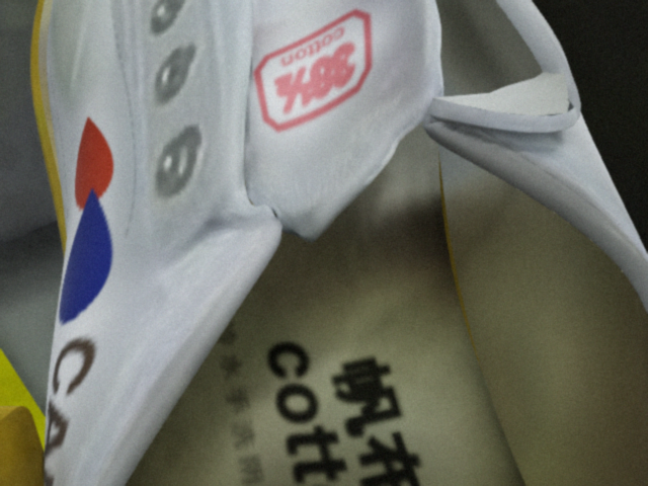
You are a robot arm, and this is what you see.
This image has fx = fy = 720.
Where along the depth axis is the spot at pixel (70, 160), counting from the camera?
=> 143 mm
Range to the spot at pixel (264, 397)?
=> 135 mm
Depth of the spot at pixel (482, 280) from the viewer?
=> 133 mm
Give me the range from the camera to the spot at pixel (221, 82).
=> 95 mm
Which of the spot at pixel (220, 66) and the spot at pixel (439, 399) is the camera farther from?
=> the spot at pixel (439, 399)
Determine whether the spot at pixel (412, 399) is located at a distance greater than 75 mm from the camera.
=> yes
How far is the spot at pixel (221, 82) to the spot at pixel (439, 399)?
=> 72 mm
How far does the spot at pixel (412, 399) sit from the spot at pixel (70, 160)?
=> 81 mm
